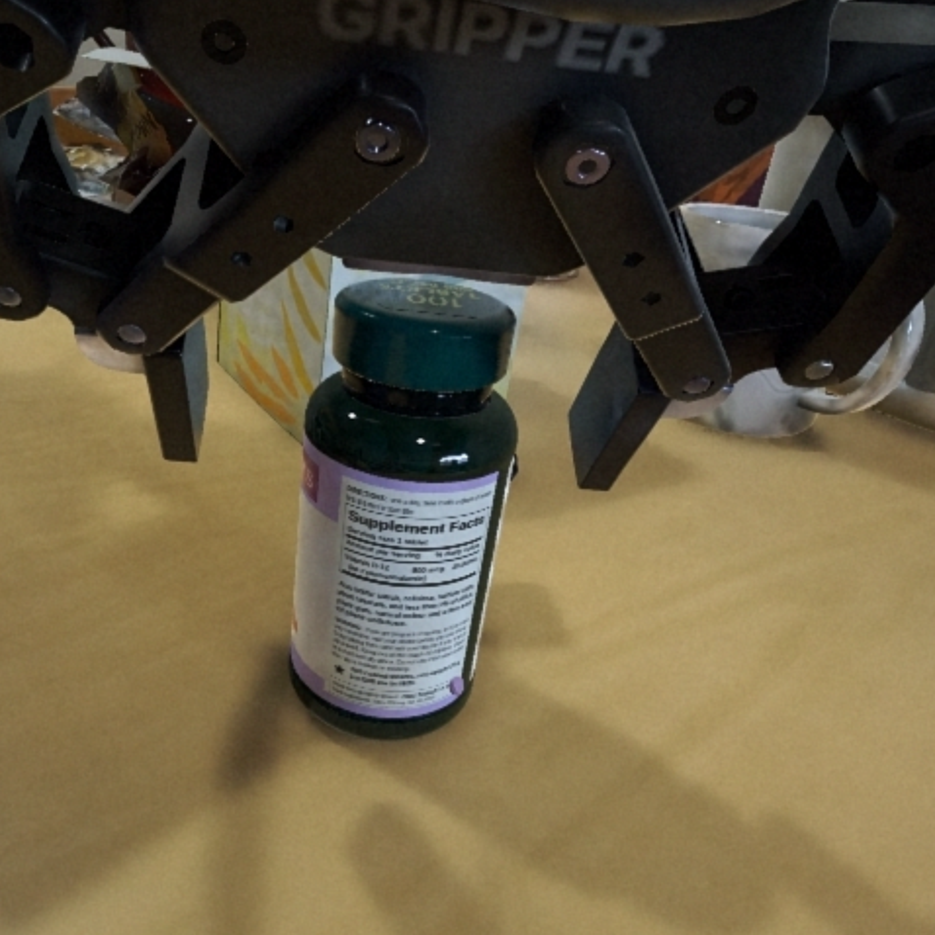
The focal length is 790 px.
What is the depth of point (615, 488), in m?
0.344
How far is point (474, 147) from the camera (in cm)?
10.1
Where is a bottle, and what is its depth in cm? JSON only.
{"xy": [394, 484], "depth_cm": 16.6}
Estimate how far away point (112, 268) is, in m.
0.127
